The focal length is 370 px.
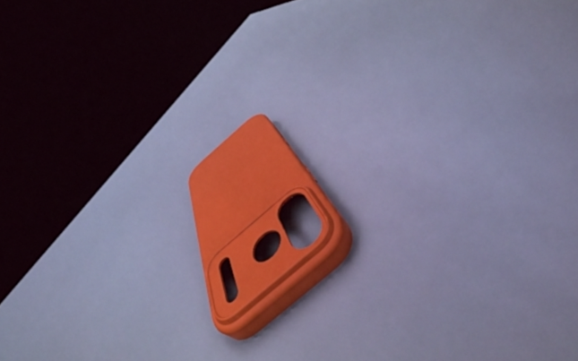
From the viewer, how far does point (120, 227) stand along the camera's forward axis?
32.5 centimetres

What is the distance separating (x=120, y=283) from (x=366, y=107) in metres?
0.21

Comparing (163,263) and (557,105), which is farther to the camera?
(163,263)

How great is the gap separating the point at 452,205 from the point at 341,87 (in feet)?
0.42

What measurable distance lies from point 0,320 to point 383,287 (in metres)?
0.40

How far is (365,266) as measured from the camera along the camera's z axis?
0.15m

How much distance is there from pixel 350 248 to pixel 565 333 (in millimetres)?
78

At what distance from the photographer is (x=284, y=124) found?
25.8 centimetres

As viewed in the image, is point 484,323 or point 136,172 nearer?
point 484,323

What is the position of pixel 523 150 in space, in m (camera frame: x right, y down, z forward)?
(0.088, -0.011, 0.135)

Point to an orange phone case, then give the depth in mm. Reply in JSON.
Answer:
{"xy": [253, 204], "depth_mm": 200}

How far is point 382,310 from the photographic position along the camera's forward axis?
0.13m

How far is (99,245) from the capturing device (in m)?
0.33

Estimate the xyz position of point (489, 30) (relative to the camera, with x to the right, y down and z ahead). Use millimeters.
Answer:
(104, -78, 188)

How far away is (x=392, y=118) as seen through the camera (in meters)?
0.19

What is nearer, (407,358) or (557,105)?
(407,358)

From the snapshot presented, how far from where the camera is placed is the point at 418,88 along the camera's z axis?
0.19 m

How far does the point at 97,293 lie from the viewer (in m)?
0.28
